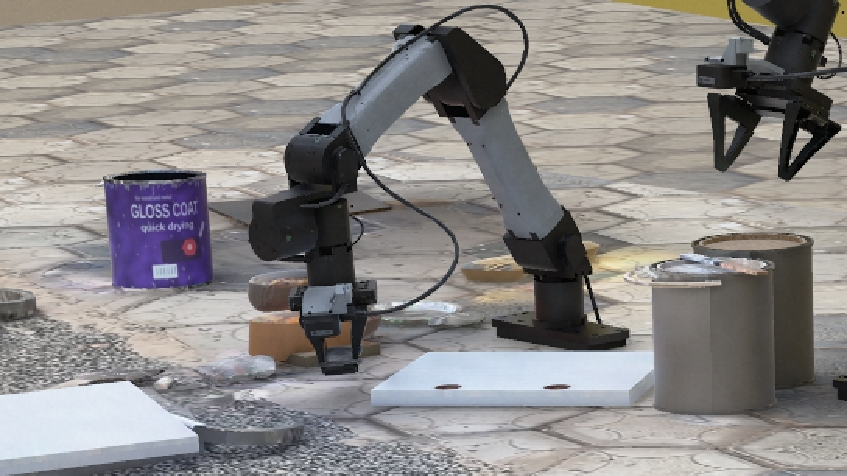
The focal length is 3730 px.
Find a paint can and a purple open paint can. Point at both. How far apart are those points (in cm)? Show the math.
Paint can: at (690, 319), depth ≈ 417.2 cm
Purple open paint can: at (153, 217), depth ≈ 513.5 cm
Difference across the image ≈ 66.5 cm
Depth difference = 513.5 − 417.2 = 96.3 cm
Total distance = √(difference across the image² + depth difference²) = √(66.5² + 96.3²) = 117.0 cm
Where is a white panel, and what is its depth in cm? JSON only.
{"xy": [464, 372], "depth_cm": 442.7}
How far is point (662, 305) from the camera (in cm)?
419.7
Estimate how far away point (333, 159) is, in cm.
434.0
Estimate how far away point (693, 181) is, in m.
6.204
